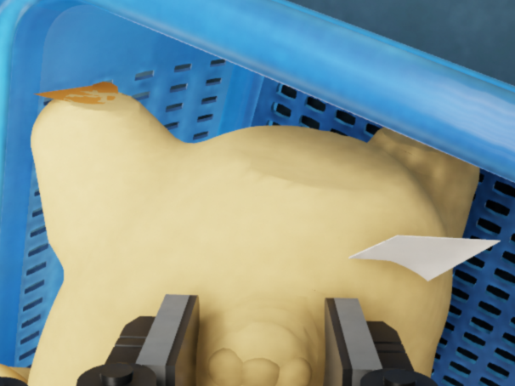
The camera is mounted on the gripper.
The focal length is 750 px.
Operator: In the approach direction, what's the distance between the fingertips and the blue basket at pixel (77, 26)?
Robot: Around 61 mm.
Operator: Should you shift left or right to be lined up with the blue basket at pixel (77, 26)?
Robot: Left.
